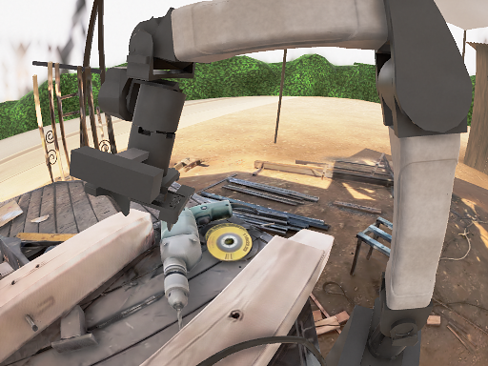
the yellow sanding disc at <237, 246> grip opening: 4 in
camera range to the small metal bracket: 9 in
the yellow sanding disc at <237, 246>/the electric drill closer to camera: The electric drill
